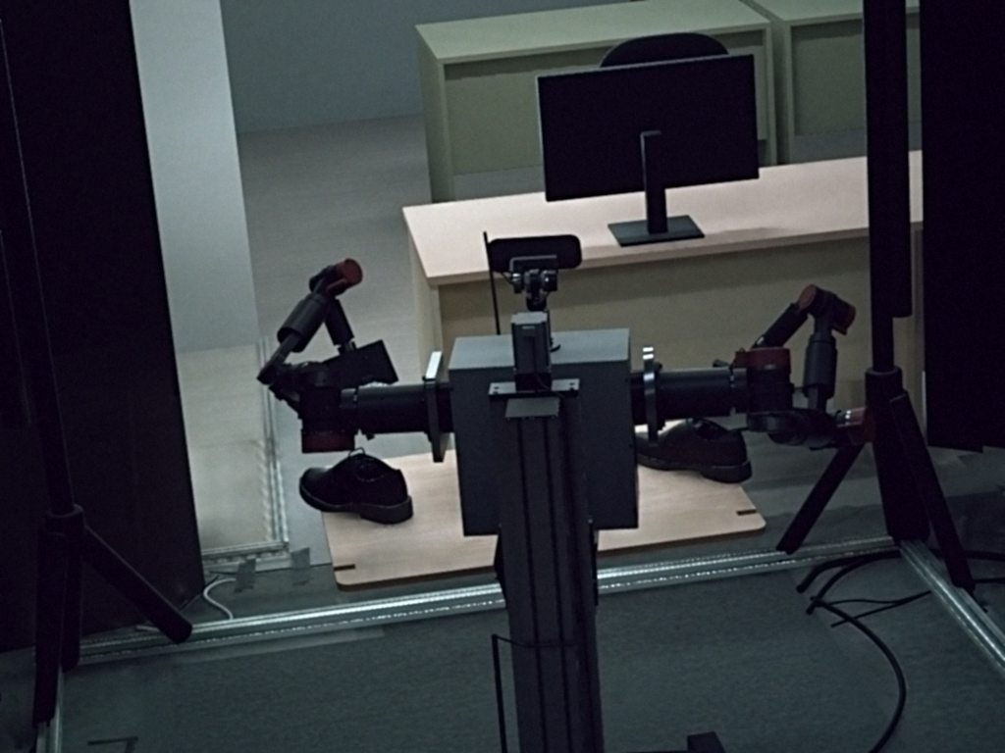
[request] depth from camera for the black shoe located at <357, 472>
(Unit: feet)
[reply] 14.5 feet
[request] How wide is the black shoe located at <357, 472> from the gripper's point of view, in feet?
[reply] 0.4 feet
